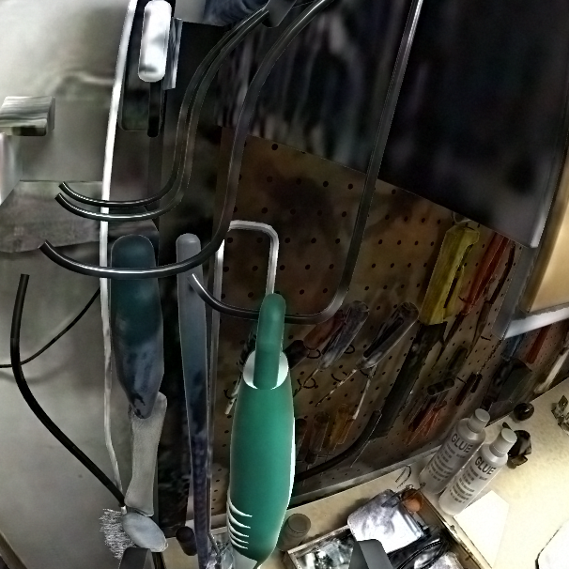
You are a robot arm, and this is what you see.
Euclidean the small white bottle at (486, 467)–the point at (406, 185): 22.0 in
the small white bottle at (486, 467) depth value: 19.2 in
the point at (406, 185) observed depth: 3.7 in
